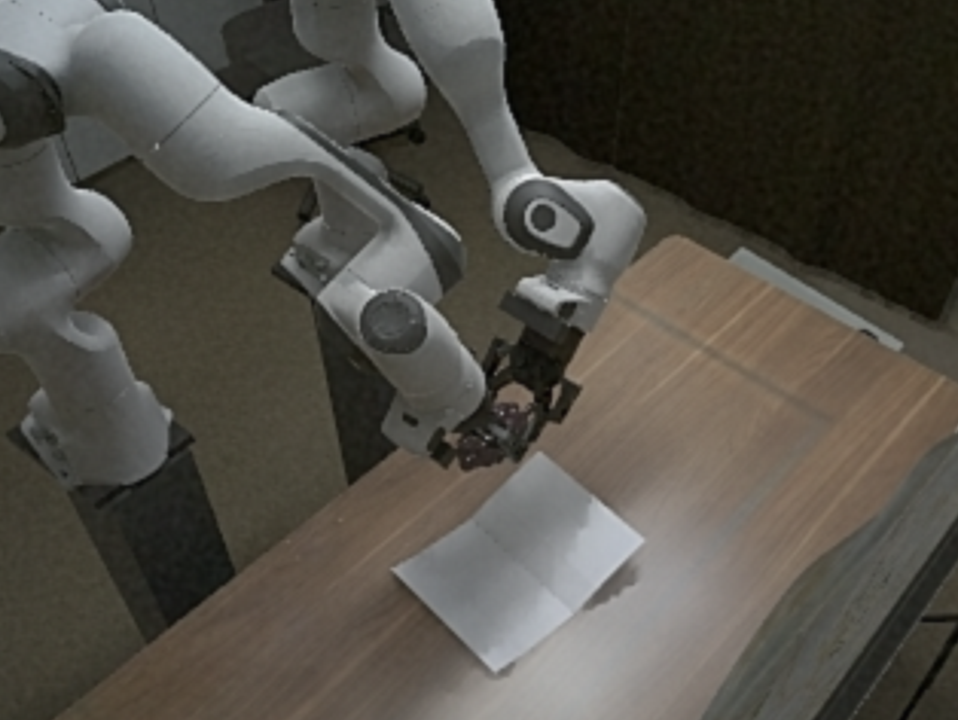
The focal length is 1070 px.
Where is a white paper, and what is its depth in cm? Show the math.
Pixel: (547, 575)
Edges: (448, 625), (585, 488)
Size in the image = √((585 − 448)² + (625 − 488)²) = 194 px
Actual size ≈ 27.3 cm
Depth = focal length × actual size ÷ size in the image = 1070 × 27.3 ÷ 194 = 150.6 cm
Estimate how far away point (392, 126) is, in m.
1.588
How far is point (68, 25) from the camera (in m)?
1.023
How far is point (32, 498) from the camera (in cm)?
257.2
